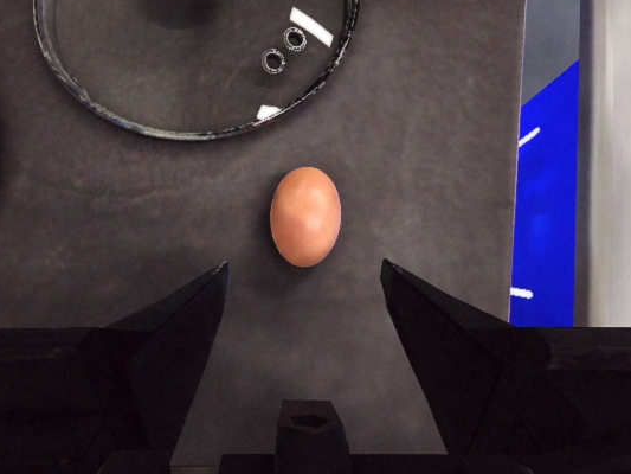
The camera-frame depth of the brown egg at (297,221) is 15 cm.
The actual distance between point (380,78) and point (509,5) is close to 12 cm.
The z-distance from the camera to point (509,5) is 23 cm.
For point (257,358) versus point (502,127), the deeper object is point (502,127).
